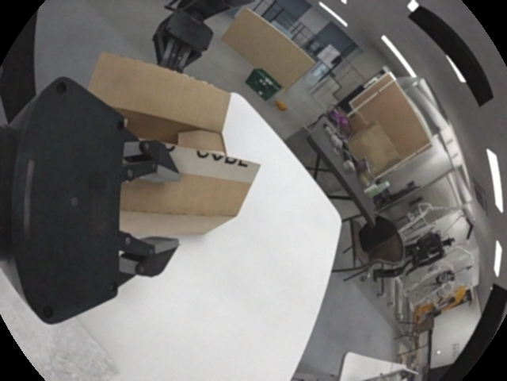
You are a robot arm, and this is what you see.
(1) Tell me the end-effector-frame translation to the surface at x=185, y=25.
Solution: In the end effector's own frame, reaching the surface at x=185, y=25 takes a move of 0.024 metres to the left, 0.259 metres up and 0.010 metres forward.
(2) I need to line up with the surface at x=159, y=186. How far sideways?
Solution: 0.014 metres to the left to line up with the surface at x=159, y=186.
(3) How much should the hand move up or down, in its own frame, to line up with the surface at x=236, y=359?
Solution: The TCP, moving up or down in the tool frame to center on the surface at x=236, y=359, needs to go 0.245 metres down.
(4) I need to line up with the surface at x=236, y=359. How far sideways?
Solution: 0.038 metres to the right to line up with the surface at x=236, y=359.
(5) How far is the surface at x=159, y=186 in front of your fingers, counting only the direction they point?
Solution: Around 0.007 metres forward.
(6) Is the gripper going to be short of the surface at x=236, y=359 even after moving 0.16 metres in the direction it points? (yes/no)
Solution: No
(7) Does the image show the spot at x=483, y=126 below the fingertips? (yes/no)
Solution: No.
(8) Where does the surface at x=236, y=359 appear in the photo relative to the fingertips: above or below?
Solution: In the photo, the surface at x=236, y=359 is below the fingertips.
